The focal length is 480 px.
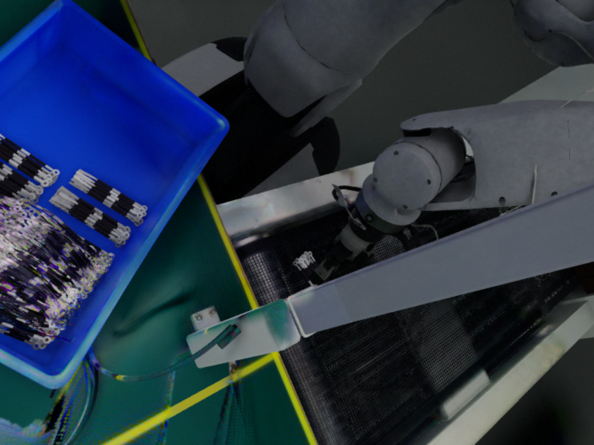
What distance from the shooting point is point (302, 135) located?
1.742 m

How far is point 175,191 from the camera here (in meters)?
0.648

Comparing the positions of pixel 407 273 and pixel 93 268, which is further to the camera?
pixel 93 268

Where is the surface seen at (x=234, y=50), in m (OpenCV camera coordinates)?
(-0.202, -0.558, 1.539)

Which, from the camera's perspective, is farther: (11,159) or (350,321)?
(11,159)

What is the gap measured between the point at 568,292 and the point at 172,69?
1.244m

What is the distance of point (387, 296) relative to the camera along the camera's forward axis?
0.397 meters

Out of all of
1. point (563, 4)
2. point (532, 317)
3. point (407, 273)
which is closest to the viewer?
point (407, 273)

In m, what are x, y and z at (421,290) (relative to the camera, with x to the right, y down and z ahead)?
(0.095, 0.051, 0.369)

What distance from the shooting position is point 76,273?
22.08 inches

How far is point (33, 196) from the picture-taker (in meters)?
0.590

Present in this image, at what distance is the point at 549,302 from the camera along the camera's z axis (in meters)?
1.205

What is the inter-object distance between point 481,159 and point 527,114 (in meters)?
0.059

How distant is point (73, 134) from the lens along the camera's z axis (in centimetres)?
65.6

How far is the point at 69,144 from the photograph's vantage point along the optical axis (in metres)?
0.648

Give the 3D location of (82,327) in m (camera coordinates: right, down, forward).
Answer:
(-0.250, 0.122, 0.544)

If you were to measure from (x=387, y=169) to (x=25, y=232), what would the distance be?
1.396 feet

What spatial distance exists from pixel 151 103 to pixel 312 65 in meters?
0.314

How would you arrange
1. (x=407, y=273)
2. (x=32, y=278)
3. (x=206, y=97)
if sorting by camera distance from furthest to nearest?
(x=206, y=97)
(x=32, y=278)
(x=407, y=273)

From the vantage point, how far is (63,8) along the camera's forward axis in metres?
0.638

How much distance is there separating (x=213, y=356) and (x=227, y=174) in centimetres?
96.0

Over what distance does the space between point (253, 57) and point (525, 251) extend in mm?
784

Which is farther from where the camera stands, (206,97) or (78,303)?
(206,97)
